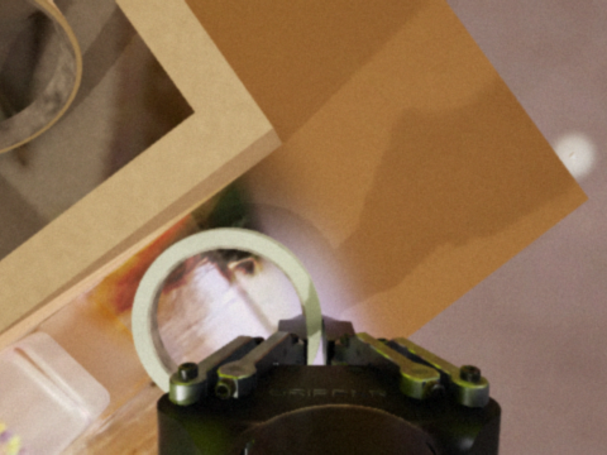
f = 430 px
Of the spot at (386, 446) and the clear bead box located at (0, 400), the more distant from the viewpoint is the clear bead box located at (0, 400).
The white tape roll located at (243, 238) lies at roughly 21 cm from the camera.
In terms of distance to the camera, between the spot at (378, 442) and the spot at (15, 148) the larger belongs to the spot at (15, 148).
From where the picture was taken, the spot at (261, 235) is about 22 cm away.
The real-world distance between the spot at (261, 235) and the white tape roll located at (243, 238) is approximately 1 cm.
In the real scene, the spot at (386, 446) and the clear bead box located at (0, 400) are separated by 21 cm, point to point.
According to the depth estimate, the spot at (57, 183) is 21 cm from the camera.
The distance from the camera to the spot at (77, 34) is 20 cm.
